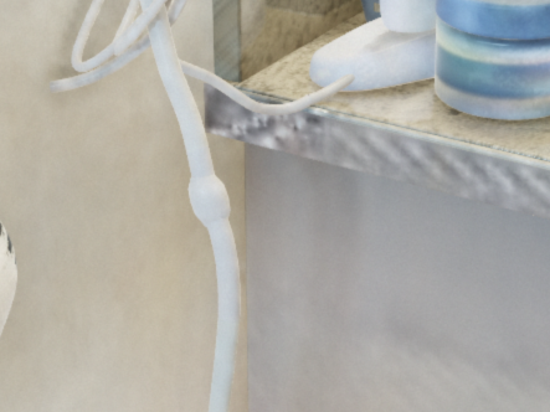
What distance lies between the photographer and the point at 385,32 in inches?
26.38

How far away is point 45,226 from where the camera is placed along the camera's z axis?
1.934ft

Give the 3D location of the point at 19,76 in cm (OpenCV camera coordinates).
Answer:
(-10.3, -5.2, 55.1)

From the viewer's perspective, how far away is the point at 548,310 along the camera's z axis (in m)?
0.659

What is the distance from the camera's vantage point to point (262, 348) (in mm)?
769

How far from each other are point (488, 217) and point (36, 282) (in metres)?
0.216

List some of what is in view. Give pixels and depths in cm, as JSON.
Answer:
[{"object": "blue round jar", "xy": [517, 80], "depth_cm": 61.0}]

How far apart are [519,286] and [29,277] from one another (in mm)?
234

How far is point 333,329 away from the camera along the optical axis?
28.96 inches

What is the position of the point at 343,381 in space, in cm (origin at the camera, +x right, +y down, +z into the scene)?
(3.7, 9.5, 74.7)

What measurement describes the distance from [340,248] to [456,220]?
7.1 cm

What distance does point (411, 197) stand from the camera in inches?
26.57

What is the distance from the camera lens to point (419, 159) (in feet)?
2.038

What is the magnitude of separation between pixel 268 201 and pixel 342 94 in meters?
0.096

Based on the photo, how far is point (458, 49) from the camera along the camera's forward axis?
0.616 meters
